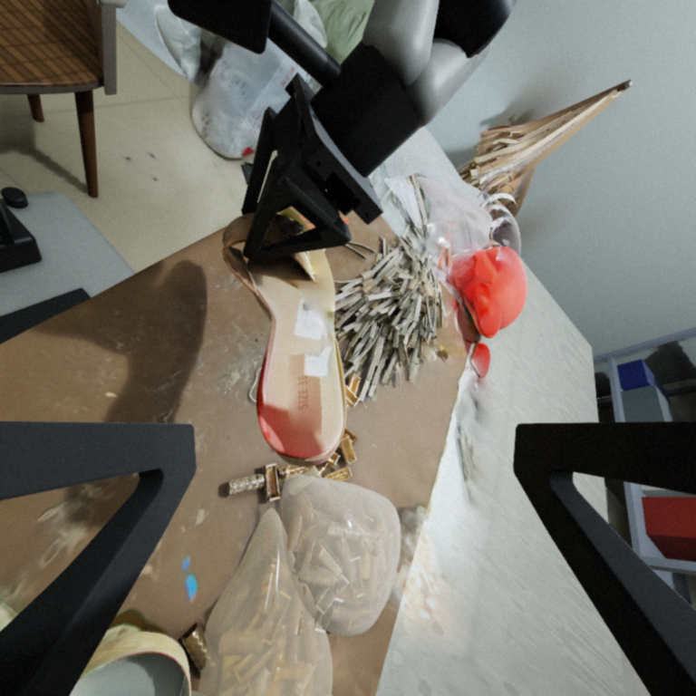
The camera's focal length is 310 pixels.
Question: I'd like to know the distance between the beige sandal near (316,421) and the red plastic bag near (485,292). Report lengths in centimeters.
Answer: 59.9 cm

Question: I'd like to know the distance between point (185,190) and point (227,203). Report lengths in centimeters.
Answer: 16.5 cm

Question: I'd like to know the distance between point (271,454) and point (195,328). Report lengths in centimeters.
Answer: 16.5 cm

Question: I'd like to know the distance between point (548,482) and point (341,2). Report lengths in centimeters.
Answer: 195.0 cm

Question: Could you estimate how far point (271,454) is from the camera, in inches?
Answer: 13.4 in

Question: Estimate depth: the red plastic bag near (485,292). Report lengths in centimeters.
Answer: 66.5 cm

